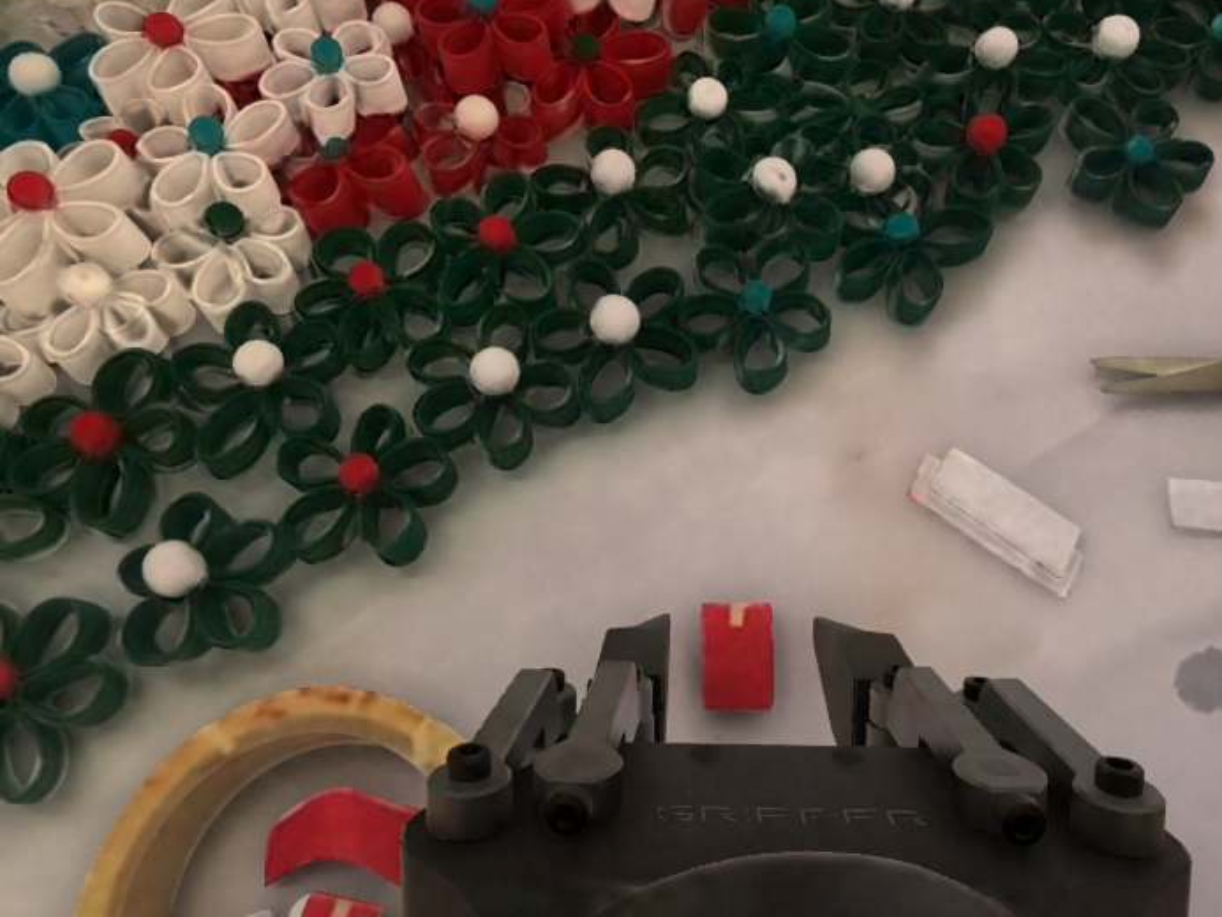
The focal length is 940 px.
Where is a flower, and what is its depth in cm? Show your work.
Pixel: (150, 574)
Edge pixels: (206, 493), (206, 655)
Apparent span = 655 − 493 = 162 px
Real span ≈ 4.0 cm
Distance = focal length × real span / apparent span = 940 × 4.0 / 162 = 23.2 cm
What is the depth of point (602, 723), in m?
0.13
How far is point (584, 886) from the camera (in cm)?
10.0
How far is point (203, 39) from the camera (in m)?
0.30
